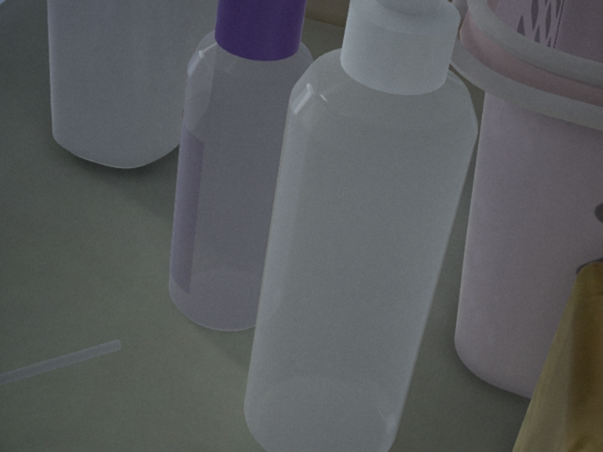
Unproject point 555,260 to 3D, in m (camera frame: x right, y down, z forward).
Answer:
(0.070, 0.009, 0.313)

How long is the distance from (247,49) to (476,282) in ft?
0.325

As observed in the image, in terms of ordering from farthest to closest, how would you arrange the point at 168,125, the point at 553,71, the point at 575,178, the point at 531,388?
the point at 168,125 > the point at 531,388 > the point at 575,178 > the point at 553,71

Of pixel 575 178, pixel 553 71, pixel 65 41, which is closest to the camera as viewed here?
pixel 553 71

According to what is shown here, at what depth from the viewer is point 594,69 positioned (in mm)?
265

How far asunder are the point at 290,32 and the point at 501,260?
0.089m

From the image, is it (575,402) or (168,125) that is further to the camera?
(168,125)

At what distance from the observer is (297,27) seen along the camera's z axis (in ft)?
1.003

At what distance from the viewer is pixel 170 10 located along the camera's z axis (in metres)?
0.386

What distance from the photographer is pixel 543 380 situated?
29.8cm

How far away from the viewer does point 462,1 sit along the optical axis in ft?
0.985

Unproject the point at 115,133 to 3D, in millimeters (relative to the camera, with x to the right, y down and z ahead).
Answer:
(-67, -34, 408)

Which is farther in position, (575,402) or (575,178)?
(575,178)

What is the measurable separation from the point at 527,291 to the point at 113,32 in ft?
0.538

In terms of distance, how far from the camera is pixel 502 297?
1.086 feet

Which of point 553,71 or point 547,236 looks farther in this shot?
point 547,236

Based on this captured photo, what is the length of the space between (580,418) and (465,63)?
90mm

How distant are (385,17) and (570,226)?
3.61 inches

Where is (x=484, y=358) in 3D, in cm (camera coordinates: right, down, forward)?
(5.7, 4.1, 35.1)

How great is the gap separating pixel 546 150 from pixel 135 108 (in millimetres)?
166

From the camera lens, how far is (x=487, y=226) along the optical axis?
322 mm

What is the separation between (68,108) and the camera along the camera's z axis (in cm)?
40.9

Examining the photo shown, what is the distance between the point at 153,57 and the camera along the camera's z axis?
392 millimetres
